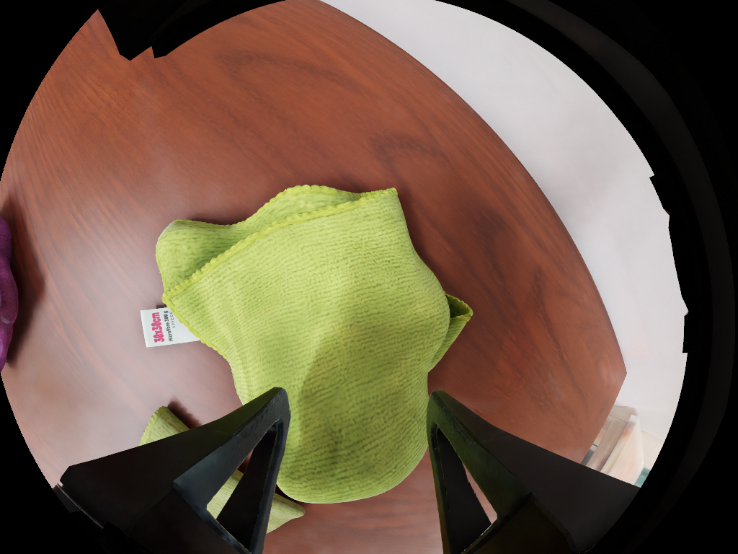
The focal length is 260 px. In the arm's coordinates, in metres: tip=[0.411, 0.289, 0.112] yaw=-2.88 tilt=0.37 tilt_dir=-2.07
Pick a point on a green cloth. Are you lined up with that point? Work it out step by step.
Green cloth: pixel (321, 264)
Going straight down, the gripper lands at: (348, 384)
Offset right in the picture: about -0.010 m
Offset up in the picture: about 0.051 m
Picture right, in the arm's axes = (cos(yaw), sin(yaw)) = (cos(-2.88), sin(-2.88)) = (-0.966, -0.259)
Picture up, in the arm's axes = (-sin(yaw), cos(yaw)) = (0.259, -0.966)
Move = offset right * picture right + offset up * picture up = -0.010 * (-0.966, -0.259) + 0.051 * (0.259, -0.966) = (0.023, -0.047) m
Target = tip + move = (0.411, 0.289) + (0.023, -0.047) = (0.434, 0.242) m
Distance to move = sqrt(0.023^2 + (-0.047)^2) = 0.052 m
Lined up (within 0.02 m)? 0.052 >= 0.02, so no
